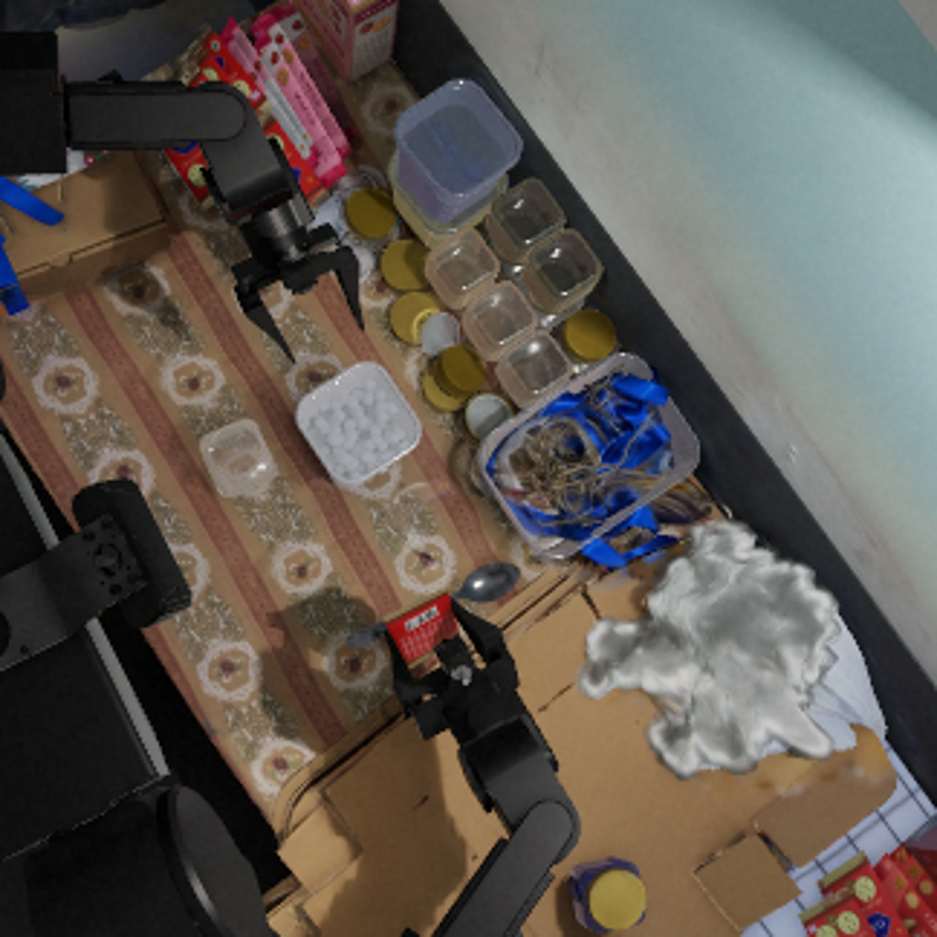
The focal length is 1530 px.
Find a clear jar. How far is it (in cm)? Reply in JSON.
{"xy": [530, 371], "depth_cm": 160.8}
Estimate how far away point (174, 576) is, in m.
0.954
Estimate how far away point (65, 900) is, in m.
0.944
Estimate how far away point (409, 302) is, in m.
1.669
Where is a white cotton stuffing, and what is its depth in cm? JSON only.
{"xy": [750, 640], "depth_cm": 153.3}
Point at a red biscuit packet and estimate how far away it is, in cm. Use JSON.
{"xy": [926, 889], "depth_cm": 162.3}
